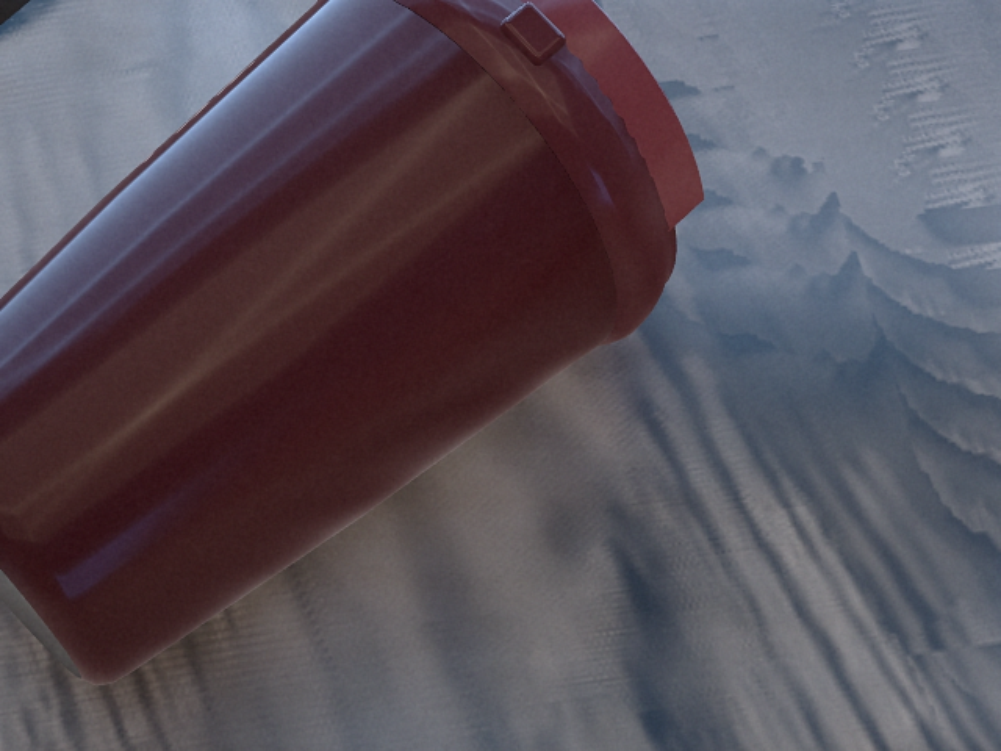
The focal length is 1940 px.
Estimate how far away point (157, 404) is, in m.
0.312
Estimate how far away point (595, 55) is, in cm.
33.5
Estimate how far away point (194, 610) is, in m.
0.328
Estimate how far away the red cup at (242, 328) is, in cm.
33.7
